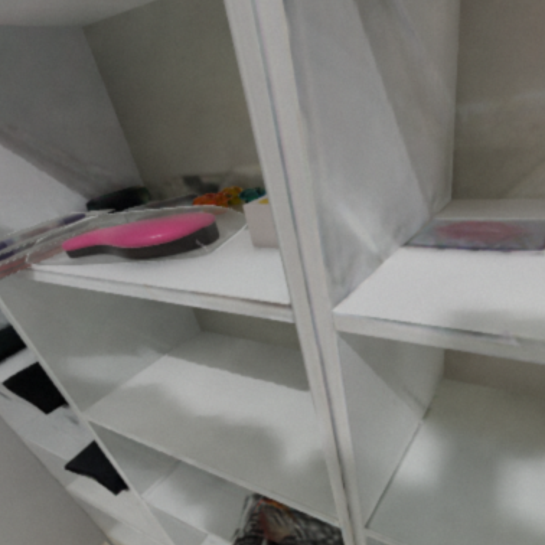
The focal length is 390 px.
[request] Distance from camera to pixel [218, 39] minus distance to the pink hairbrush near [182, 225]: what is it?
[reply] 17.0 cm
[request] How much distance separates the camera from pixel [254, 271]?
[reply] 35.3 cm
[request] Nearer to camera: pixel [263, 392], or pixel [420, 483]?
[reply] pixel [420, 483]
[request] Does pixel [172, 485] sit beyond the 46 cm mark from the camera? Yes or no?
[reply] yes
[request] If I'm looking through this camera, how far away is pixel [175, 51]?
[reply] 62.7 cm
